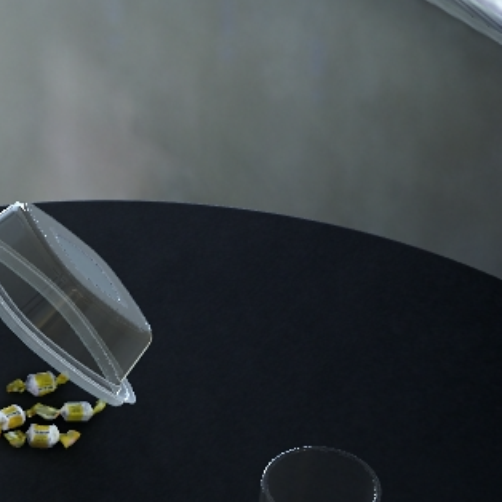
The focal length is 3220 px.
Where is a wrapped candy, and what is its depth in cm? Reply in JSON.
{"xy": [48, 413], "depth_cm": 261.2}
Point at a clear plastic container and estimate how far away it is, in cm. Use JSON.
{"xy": [74, 293], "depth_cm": 247.0}
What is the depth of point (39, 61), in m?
3.49
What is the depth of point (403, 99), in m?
3.05
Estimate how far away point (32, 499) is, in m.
2.54
